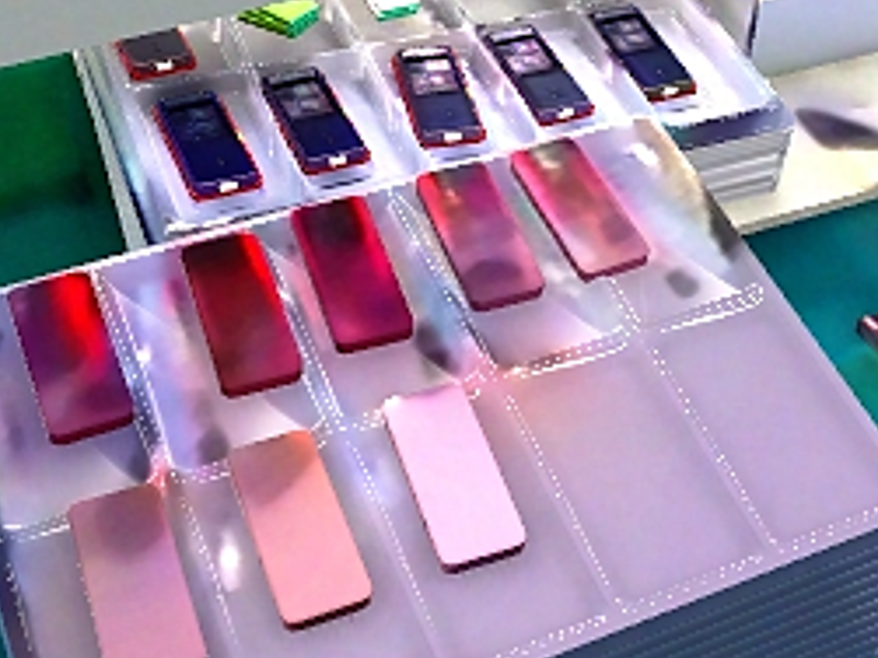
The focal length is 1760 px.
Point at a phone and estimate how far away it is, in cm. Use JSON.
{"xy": [124, 523], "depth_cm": 93.6}
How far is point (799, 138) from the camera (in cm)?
145.4
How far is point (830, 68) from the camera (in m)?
1.52
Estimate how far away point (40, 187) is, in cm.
136.0
